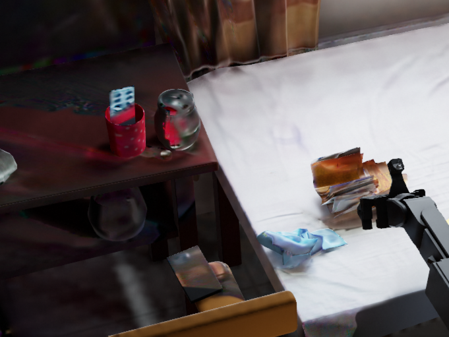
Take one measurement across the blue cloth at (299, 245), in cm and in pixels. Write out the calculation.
Actual span ≈ 17.3 cm
Opposite edges: (268, 248), (346, 243)
Span in pixels = √((346 - 268)² + (248 - 243)²) = 78 px
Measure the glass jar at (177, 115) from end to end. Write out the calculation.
Actual span ≈ 13.8 cm
Opposite edges: (177, 89), (177, 150)
Span in pixels = 150 - 89 = 61 px
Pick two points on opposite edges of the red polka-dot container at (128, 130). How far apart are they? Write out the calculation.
Actual span ≈ 8.3 cm
Opposite edges: (108, 133), (144, 128)
Span in pixels = √((144 - 108)² + (133 - 128)²) = 36 px
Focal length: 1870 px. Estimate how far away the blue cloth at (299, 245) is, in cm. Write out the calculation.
Depth = focal length · actual span / span in pixels = 1870 · 17.3 / 78 = 414.8 cm
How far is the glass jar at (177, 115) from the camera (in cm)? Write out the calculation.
Depth = focal length · actual span / span in pixels = 1870 · 13.8 / 61 = 423.0 cm
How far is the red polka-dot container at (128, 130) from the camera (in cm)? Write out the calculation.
Depth = focal length · actual span / span in pixels = 1870 · 8.3 / 36 = 431.1 cm
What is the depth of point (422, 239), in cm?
367.7
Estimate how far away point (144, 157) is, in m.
4.205
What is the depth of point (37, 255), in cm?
432.2
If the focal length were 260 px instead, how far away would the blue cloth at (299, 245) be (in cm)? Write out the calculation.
Depth = focal length · actual span / span in pixels = 260 · 17.3 / 78 = 57.7 cm
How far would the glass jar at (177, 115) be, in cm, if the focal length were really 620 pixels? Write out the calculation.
Depth = focal length · actual span / span in pixels = 620 · 13.8 / 61 = 140.3 cm
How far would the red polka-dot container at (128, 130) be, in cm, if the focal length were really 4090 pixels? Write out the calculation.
Depth = focal length · actual span / span in pixels = 4090 · 8.3 / 36 = 943.0 cm
